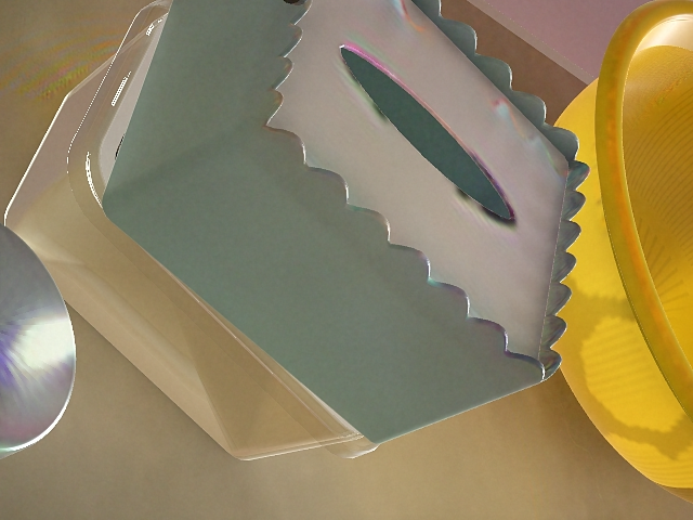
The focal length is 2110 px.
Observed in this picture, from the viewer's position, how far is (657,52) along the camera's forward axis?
1.136 meters

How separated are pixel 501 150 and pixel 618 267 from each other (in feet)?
0.625

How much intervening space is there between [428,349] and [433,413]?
0.127ft

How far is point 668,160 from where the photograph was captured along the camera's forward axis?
1214 mm

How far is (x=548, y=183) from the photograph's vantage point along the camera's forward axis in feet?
2.810

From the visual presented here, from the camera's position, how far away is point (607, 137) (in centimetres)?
101.0

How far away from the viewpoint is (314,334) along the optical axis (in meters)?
0.798

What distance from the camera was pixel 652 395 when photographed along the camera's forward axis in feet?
3.340

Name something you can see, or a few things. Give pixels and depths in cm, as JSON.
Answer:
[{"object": "teal tissue box", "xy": [271, 225], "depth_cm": 75.7}]

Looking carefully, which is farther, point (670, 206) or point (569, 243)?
point (670, 206)

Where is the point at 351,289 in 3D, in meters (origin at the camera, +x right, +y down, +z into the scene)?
(0.002, 0.011, 0.775)

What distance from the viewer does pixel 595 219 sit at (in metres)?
1.024

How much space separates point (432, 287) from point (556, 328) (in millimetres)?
70

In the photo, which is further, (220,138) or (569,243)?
(569,243)

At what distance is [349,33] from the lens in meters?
0.785

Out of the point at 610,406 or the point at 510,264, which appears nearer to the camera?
the point at 510,264

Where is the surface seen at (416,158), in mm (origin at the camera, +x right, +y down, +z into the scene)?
(26, -38, 790)

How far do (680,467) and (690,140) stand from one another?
24.3cm
